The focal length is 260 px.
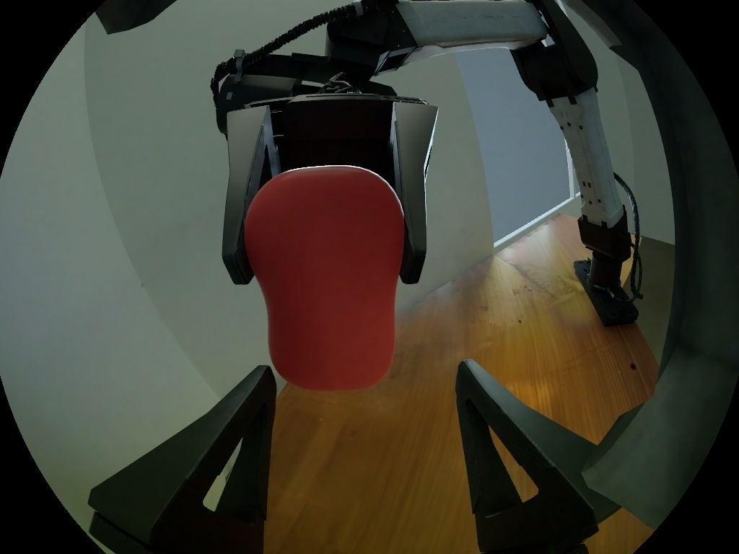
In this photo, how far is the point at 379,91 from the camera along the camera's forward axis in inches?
7.03

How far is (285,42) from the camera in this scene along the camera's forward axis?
134 mm

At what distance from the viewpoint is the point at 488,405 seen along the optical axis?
0.230 feet

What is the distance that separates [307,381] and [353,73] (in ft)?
0.710

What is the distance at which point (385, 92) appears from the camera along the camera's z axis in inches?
7.08

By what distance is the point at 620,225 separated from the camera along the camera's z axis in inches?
10.35

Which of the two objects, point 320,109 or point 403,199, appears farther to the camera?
point 320,109

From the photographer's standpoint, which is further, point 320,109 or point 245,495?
point 320,109

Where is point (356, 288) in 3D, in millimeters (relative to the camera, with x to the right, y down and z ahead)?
(-4, 4, 77)

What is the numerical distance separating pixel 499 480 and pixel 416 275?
3.24 inches

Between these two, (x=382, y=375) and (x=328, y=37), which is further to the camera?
(x=328, y=37)

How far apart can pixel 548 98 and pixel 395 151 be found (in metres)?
0.313

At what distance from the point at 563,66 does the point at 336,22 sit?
244 mm

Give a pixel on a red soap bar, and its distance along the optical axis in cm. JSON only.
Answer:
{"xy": [350, 250], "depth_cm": 7.1}

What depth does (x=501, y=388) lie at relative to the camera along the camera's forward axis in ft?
0.241

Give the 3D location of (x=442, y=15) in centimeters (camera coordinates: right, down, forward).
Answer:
(6.5, -23.3, 14.5)

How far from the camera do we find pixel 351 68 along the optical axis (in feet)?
0.514

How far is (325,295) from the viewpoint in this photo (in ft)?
0.252
